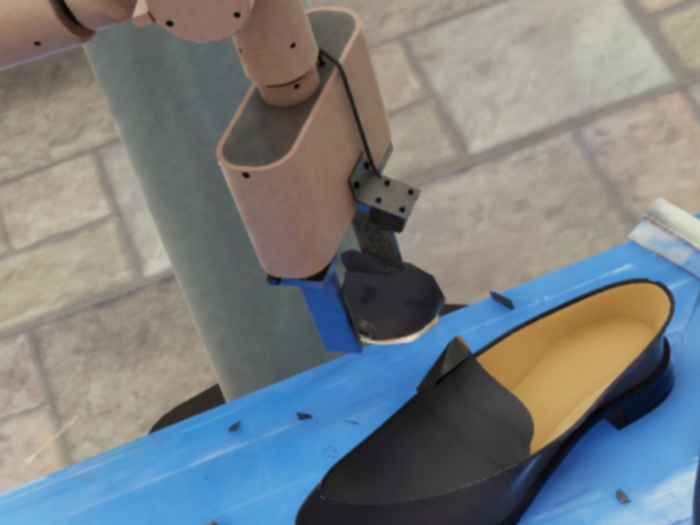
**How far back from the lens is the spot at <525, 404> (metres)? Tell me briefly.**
Roughly 1.64 m from the viewpoint.

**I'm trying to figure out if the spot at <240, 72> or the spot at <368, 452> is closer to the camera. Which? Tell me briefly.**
That's the spot at <368, 452>.

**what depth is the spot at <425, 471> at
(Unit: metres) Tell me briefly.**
About 1.58 m from the camera.

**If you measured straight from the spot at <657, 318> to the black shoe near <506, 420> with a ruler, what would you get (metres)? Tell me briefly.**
Straight line: 0.13 m.

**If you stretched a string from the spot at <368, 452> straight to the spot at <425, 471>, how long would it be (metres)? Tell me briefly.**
The distance is about 0.04 m.

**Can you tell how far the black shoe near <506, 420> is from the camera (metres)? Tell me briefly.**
1.58 m.

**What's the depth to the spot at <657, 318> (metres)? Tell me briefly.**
That's 1.63 m.

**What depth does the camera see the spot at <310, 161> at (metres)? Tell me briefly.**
Approximately 1.50 m.

